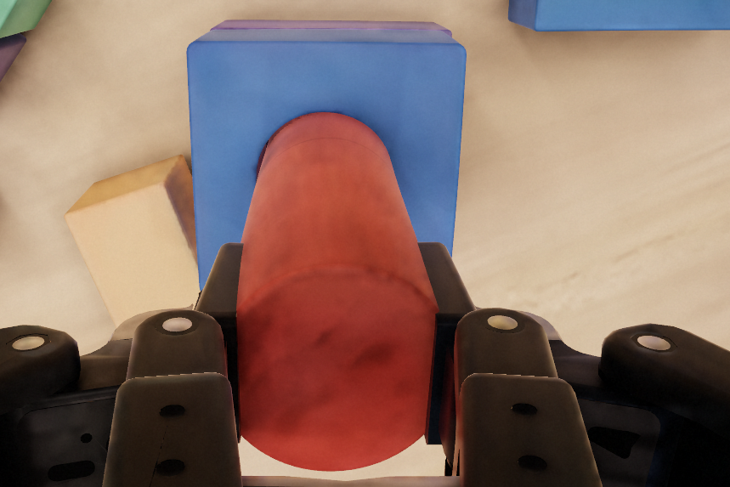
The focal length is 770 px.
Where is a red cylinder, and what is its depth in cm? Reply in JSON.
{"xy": [350, 394], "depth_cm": 11.9}
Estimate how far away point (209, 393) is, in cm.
7.8
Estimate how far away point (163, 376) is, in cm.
8.2
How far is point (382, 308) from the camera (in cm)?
11.3
